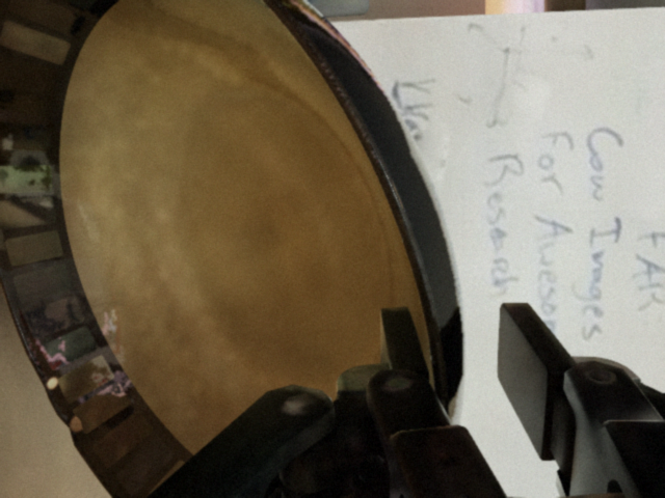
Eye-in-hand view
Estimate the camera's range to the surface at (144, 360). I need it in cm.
Approximately 26.4 centimeters.
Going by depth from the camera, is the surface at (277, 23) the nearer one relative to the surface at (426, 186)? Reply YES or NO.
NO.
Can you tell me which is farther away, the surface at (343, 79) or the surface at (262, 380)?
The surface at (262, 380).
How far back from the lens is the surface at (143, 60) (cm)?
Approximately 21.8 centimeters.
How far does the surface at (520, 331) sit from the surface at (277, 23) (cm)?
Approximately 9.5 centimeters.
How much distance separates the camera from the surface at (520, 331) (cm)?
Approximately 15.1 centimeters.
